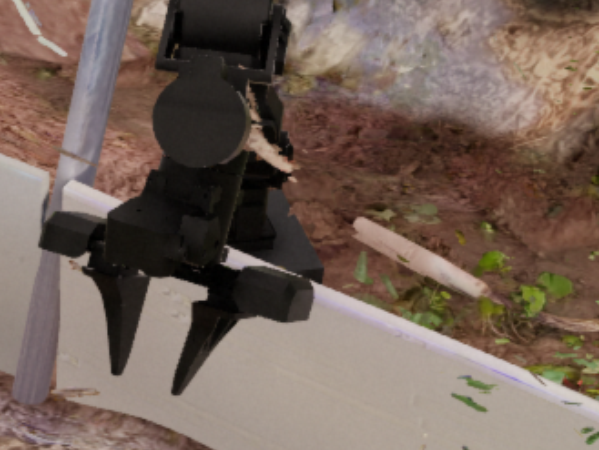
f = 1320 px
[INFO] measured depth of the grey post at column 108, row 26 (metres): 0.989
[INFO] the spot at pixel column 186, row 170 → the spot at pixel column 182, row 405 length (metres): 0.261
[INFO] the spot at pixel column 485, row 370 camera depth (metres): 0.905
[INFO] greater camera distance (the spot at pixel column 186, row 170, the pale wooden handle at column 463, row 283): pale wooden handle at column 463, row 283
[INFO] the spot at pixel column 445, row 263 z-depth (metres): 1.347
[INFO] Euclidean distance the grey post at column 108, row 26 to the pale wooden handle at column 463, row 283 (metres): 0.504
